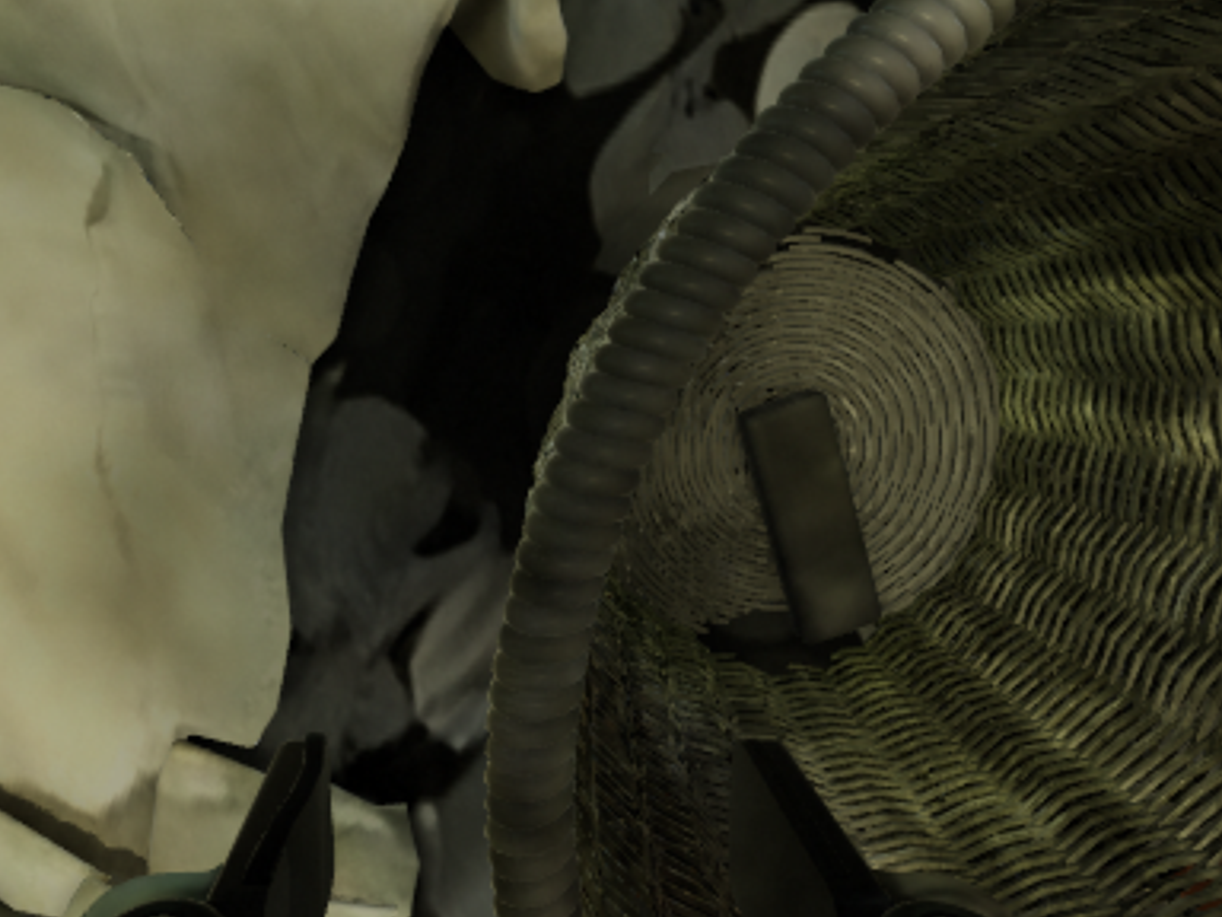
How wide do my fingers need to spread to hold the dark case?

3.7 centimetres

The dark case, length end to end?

10.3 centimetres

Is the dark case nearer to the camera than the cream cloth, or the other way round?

the cream cloth

